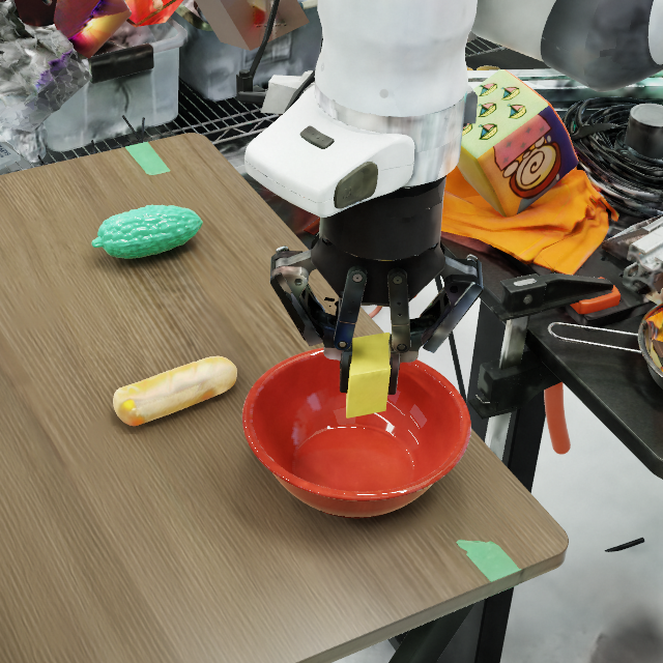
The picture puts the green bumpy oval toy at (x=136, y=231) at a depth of 1128 mm.
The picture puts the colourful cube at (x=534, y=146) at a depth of 1087 mm.
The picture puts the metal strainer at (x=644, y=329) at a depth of 1000 mm.
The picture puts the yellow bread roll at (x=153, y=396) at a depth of 984 mm.
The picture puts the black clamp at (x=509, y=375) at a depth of 1043 mm.
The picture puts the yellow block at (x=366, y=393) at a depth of 882 mm.
